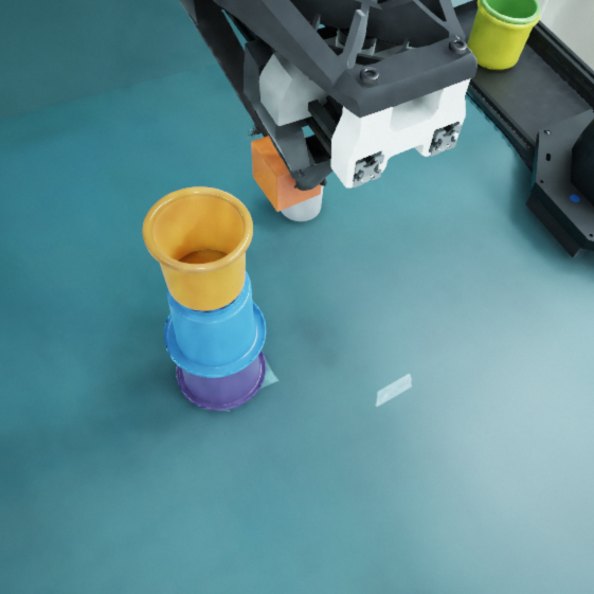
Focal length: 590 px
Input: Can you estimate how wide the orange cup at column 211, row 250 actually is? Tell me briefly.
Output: Something like 5.9 centimeters.
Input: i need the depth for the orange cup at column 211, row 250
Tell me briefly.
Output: Around 39.3 centimeters.
